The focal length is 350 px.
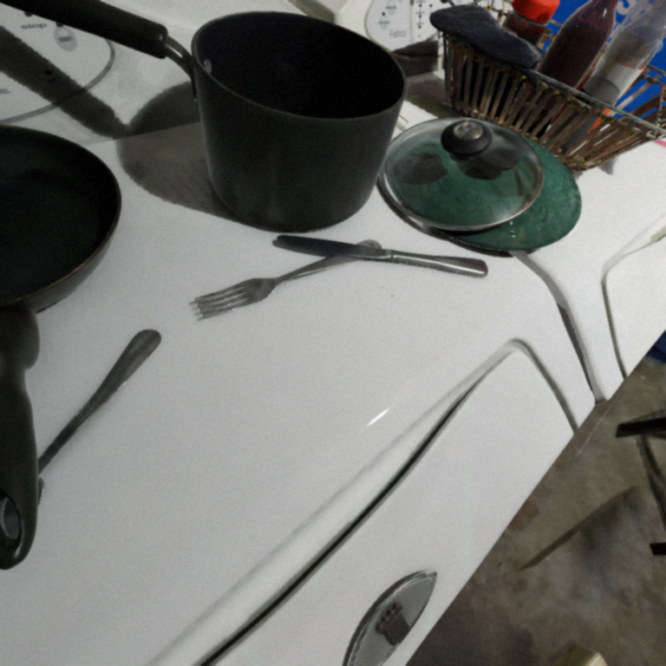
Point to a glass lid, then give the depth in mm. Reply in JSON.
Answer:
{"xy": [457, 179], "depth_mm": 383}

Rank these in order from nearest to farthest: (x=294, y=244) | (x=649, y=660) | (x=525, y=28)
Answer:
(x=294, y=244), (x=525, y=28), (x=649, y=660)

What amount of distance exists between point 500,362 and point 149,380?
12.30 inches

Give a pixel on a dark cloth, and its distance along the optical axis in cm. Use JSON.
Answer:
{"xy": [514, 53], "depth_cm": 43.1}

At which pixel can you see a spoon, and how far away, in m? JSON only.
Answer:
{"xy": [146, 337], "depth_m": 0.266}

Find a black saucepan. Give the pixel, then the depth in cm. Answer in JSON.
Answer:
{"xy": [306, 158], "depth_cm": 28.3}

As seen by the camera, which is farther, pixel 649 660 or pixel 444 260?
pixel 649 660

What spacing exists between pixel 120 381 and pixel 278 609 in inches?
7.26

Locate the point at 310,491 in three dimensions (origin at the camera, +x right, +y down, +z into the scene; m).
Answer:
(-0.016, 0.109, 0.238)

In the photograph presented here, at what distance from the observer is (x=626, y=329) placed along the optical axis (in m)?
0.447

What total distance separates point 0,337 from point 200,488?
15.0 cm

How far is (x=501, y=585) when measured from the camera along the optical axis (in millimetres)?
1042

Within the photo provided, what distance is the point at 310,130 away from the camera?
26.4 cm

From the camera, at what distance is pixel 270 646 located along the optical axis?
21.4 centimetres

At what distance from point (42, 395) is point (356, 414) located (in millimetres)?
219

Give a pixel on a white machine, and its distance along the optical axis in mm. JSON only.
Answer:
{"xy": [421, 515], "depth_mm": 278}

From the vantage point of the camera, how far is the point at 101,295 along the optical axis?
281mm

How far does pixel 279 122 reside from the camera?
259 millimetres

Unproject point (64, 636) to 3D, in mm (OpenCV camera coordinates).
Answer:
(-138, 156, 179)

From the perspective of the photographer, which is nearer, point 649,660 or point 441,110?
point 441,110

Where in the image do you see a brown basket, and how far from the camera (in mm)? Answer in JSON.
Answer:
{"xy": [579, 165], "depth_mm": 507}

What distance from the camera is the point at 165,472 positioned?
0.225 m

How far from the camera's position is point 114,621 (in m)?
0.185
